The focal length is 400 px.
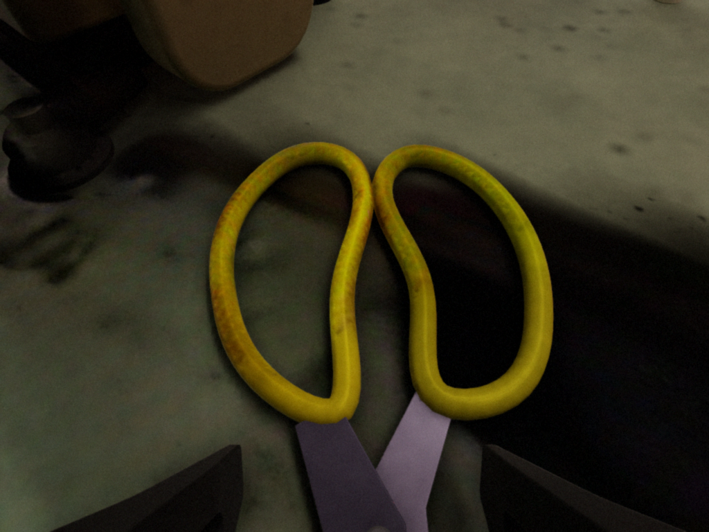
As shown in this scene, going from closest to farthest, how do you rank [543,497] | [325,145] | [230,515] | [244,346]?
[543,497] → [230,515] → [244,346] → [325,145]

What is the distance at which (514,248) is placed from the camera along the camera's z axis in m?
0.15

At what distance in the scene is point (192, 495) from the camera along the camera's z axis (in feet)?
0.22

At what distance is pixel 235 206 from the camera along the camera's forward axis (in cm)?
15.2

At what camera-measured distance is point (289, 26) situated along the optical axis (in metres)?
0.21

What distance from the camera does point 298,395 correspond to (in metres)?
0.11

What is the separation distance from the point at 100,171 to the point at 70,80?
0.172ft

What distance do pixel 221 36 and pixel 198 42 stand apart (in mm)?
12

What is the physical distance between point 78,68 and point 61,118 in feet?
0.12

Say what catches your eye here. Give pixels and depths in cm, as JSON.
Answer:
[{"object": "yellow handled scissors", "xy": [367, 503], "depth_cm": 9.8}]

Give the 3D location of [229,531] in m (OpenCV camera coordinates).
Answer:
(-0.027, 0.057, 0.086)

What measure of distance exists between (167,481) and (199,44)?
17.8 centimetres

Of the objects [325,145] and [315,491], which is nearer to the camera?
[315,491]

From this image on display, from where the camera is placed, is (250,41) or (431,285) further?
(250,41)

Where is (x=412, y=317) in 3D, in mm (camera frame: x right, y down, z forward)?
(18, 16, 127)

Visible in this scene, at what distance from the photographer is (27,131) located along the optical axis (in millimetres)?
161

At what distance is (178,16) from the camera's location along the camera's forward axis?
16.4 centimetres

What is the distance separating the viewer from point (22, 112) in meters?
0.16
